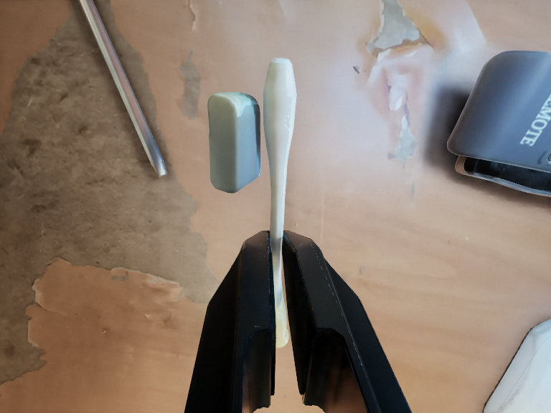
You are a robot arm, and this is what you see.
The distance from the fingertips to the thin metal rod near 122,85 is 118mm.
